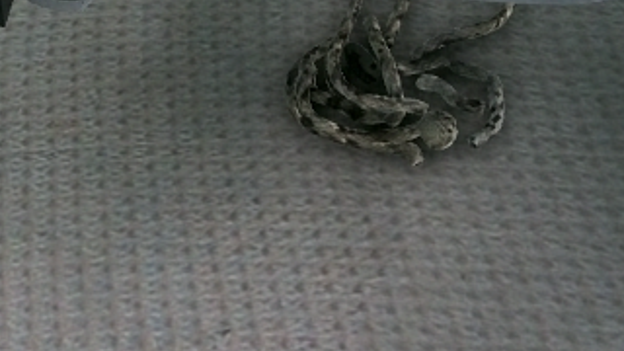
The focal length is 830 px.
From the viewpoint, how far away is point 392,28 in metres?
0.383

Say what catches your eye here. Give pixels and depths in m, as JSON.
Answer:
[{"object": "braided cord", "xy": [361, 61], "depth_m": 0.368}]

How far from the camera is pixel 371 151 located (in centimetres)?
36.4

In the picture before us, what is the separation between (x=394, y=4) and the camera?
1.284ft

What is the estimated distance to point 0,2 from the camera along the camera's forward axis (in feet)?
0.807

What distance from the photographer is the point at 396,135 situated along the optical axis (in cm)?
35.8
